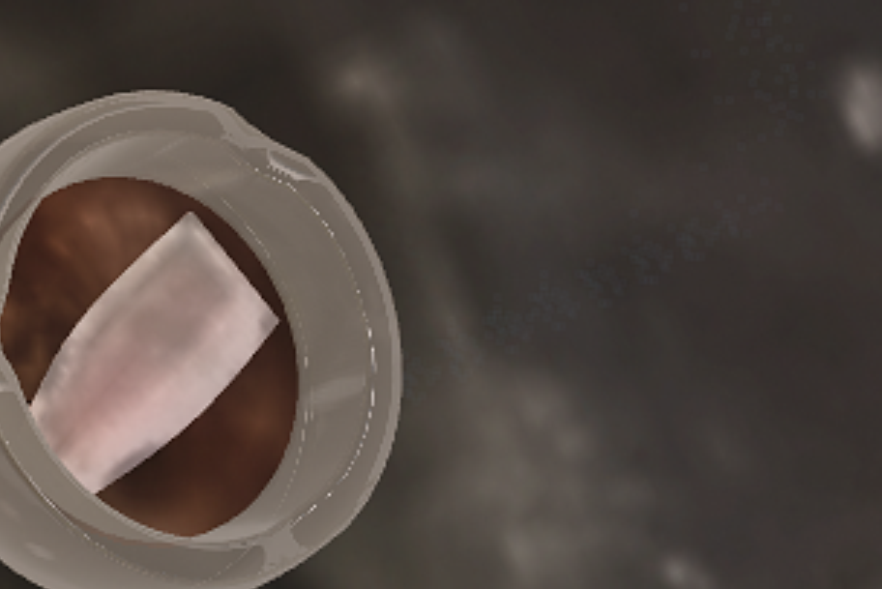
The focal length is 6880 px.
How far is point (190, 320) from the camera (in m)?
1.428
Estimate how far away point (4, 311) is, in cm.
141.0
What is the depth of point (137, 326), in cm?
142.2
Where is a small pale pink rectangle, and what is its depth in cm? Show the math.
Location: (117, 355)
Edge pixels: (94, 304), (201, 411)
Size in the image = sqrt((201 - 94)^2 + (411 - 304)^2) = 151 px
True size: about 3.2 cm
Distance from the camera = focal length * true size / size in the image = 6880 * 3.2 / 151 = 145.8 cm
